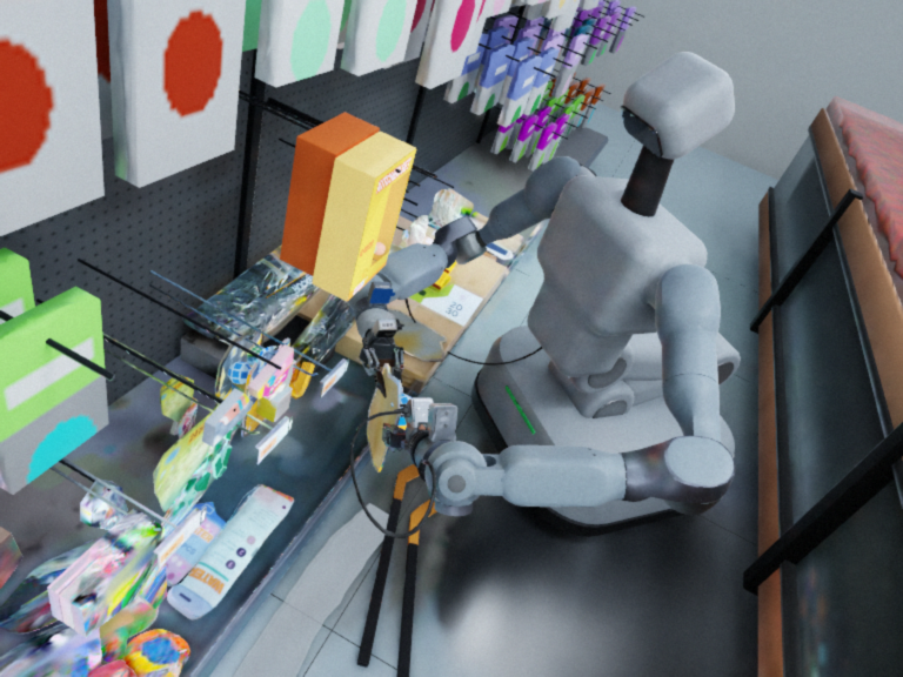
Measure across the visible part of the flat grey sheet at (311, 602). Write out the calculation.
Real span: about 9.4 cm
Opposite edges: (291, 589), (329, 614)
Span in pixels = sqrt((329 - 291)^2 + (614 - 589)^2) = 45 px
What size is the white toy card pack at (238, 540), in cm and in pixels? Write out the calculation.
Real span: about 27.7 cm
Opposite edges: (181, 613), (278, 491)
Span in pixels = sqrt((278 - 181)^2 + (613 - 491)^2) = 156 px
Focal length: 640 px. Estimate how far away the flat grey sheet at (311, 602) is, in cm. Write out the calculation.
Depth = focal length * real span / span in pixels = 640 * 9.4 / 45 = 133.7 cm
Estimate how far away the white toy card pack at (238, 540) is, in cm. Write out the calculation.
Depth = focal length * real span / span in pixels = 640 * 27.7 / 156 = 113.6 cm
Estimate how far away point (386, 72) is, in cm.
179.1
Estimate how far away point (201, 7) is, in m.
0.59
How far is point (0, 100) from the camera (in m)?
0.46
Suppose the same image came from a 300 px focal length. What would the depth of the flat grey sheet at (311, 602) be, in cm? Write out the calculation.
Depth = focal length * real span / span in pixels = 300 * 9.4 / 45 = 62.7 cm
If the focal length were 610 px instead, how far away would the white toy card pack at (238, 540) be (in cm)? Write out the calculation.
Depth = focal length * real span / span in pixels = 610 * 27.7 / 156 = 108.3 cm
